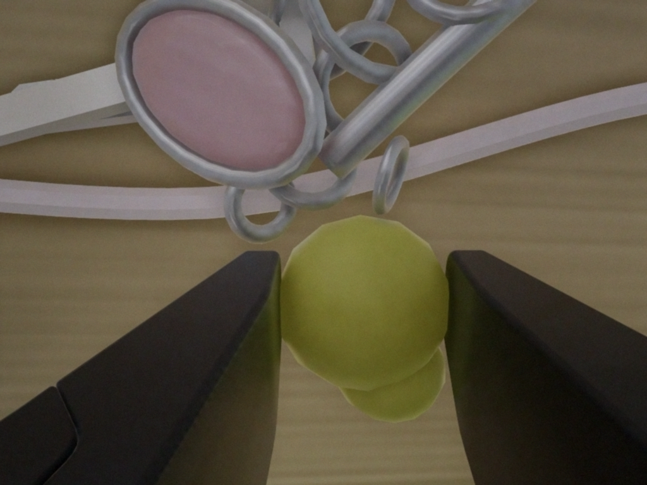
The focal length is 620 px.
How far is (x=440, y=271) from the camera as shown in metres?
0.072

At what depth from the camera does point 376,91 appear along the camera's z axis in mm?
71

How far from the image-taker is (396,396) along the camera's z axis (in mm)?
73

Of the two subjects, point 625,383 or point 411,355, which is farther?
point 411,355

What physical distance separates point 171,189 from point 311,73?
4.4 centimetres

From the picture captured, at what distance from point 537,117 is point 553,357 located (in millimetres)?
68

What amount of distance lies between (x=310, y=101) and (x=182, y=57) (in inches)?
0.74

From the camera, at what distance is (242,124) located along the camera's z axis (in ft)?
0.232

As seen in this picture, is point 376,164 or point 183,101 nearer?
point 183,101

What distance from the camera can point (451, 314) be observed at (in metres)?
0.071

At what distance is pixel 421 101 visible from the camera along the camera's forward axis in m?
0.070

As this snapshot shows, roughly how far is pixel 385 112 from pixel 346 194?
0.011 meters

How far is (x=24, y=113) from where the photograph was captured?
0.090 meters

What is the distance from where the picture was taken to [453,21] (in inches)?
2.65

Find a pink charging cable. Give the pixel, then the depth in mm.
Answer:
(563,121), 104 mm

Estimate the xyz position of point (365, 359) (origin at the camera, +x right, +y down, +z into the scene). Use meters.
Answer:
(0.005, 0.013, 0.068)

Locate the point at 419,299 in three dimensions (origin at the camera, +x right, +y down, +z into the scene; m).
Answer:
(0.011, 0.006, 0.068)

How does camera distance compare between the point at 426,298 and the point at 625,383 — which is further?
the point at 426,298
